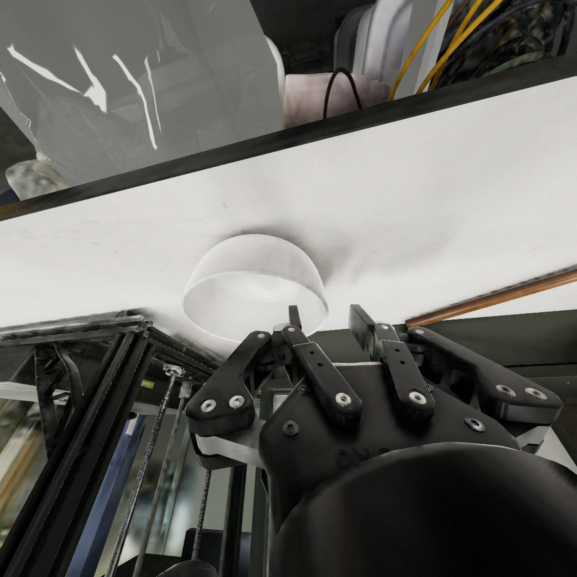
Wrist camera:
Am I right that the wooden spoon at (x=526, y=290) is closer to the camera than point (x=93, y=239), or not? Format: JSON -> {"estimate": false}
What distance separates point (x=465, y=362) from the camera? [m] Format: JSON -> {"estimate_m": 0.092}
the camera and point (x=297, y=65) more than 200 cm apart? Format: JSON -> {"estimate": false}
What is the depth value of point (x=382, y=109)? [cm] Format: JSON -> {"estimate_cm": 11.1}
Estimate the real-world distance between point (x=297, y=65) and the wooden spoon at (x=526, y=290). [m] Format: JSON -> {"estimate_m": 0.914}
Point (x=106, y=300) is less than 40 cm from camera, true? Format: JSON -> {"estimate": true}
